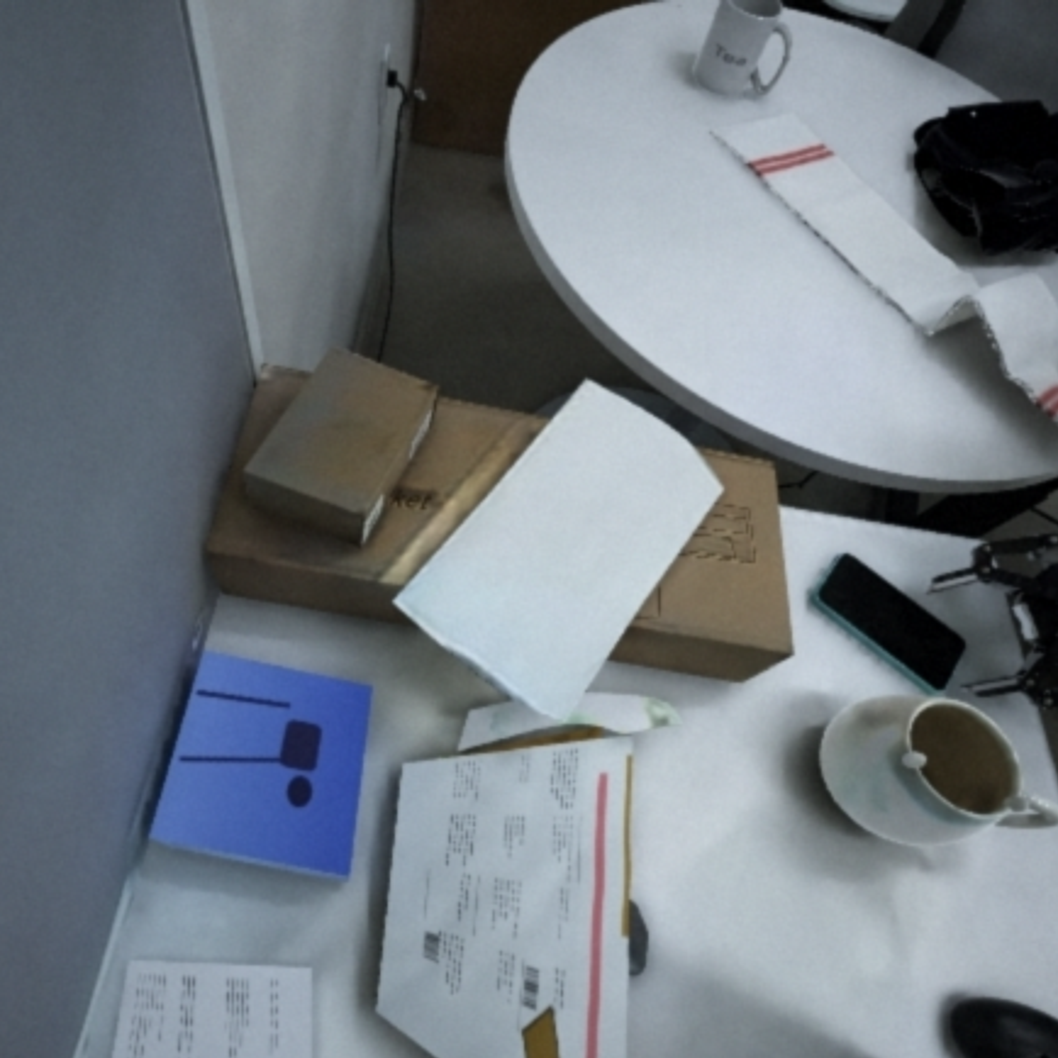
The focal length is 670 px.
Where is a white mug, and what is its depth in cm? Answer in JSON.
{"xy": [732, 40], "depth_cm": 90.1}
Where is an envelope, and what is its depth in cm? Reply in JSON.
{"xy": [503, 995], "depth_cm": 42.1}
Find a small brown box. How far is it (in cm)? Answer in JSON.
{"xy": [332, 481], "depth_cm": 46.1}
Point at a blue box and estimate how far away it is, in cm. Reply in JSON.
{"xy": [254, 732], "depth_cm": 46.6}
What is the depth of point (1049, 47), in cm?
105.3
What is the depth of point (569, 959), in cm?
43.5
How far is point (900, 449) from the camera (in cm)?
72.5
